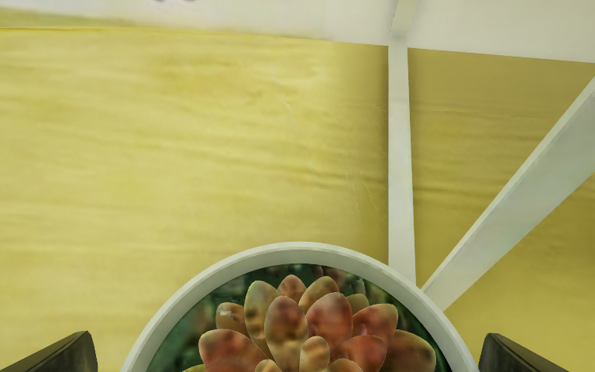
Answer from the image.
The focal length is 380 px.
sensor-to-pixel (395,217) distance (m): 0.193
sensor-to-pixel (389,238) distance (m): 0.188
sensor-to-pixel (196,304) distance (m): 0.118
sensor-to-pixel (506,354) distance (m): 0.084
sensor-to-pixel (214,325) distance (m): 0.115
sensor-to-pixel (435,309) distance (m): 0.102
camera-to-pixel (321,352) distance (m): 0.083
